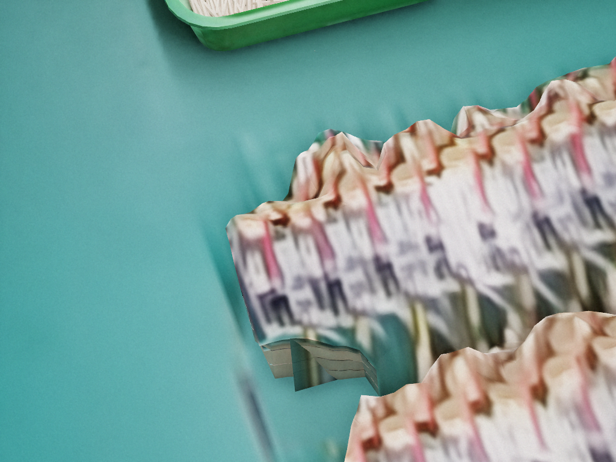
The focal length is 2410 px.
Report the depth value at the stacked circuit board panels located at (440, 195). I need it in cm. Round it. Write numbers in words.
seventy centimetres
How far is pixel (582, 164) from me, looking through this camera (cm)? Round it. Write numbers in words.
seventy centimetres
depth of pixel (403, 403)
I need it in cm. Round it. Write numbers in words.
sixty-six centimetres
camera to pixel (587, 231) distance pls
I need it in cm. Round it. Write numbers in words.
sixty-nine centimetres
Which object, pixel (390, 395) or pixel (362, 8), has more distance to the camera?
pixel (362, 8)
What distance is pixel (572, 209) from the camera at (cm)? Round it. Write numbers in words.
seventy centimetres
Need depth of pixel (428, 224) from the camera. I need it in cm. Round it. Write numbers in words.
seventy centimetres
